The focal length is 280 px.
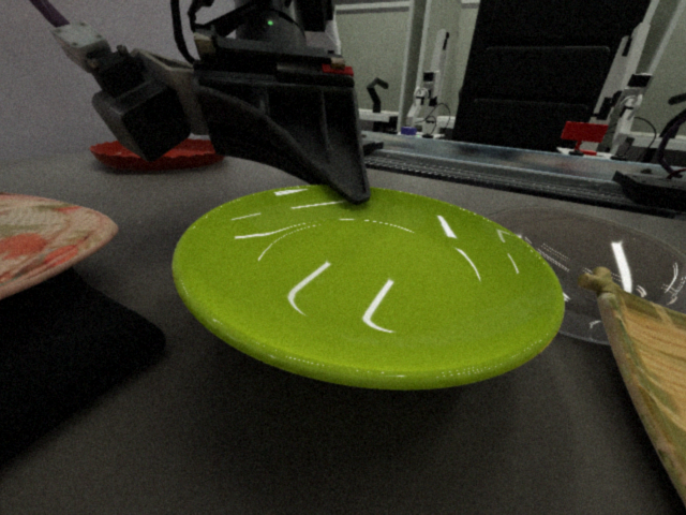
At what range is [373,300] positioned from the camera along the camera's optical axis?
0.107m

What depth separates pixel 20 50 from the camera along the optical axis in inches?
17.61

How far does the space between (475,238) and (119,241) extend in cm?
24.5

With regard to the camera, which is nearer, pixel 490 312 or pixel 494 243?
pixel 490 312

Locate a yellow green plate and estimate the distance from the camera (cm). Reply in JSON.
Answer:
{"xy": [412, 266], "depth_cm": 13.1}

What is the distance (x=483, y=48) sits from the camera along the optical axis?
3.548 feet

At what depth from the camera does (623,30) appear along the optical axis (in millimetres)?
869

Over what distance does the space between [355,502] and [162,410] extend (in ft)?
0.243

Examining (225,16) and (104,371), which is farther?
(225,16)

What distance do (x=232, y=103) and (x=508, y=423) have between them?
21.4 centimetres

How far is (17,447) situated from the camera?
9.3 cm

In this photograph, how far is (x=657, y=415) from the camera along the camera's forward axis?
8.4 cm

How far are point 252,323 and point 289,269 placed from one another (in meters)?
0.042

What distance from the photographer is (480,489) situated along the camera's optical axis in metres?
0.082

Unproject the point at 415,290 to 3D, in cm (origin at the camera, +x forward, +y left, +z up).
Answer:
(11.5, -3.1, -1.4)

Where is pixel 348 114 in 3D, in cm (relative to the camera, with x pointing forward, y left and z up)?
(20.2, -0.6, 10.3)

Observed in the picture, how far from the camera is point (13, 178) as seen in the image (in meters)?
0.349

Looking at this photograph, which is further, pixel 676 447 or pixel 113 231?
pixel 113 231
